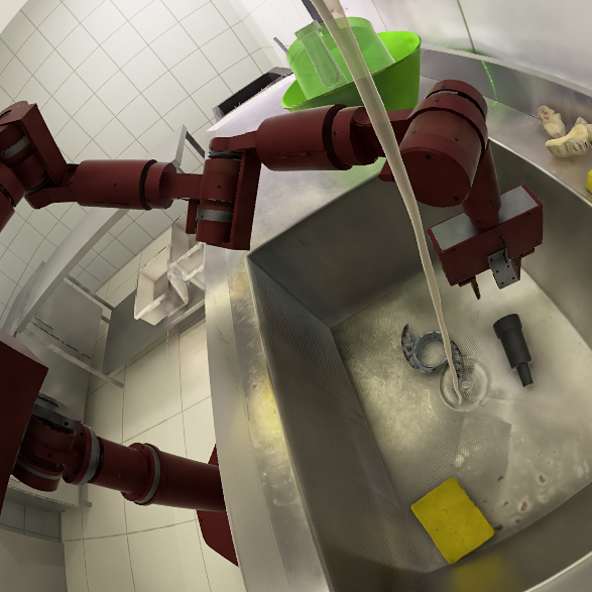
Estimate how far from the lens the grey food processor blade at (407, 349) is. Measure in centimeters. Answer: 51.4 cm
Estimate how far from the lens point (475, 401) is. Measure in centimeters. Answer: 43.4 cm
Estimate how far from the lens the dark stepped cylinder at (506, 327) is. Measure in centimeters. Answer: 41.6 cm
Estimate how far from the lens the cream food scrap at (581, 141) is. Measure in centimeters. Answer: 23.5 cm
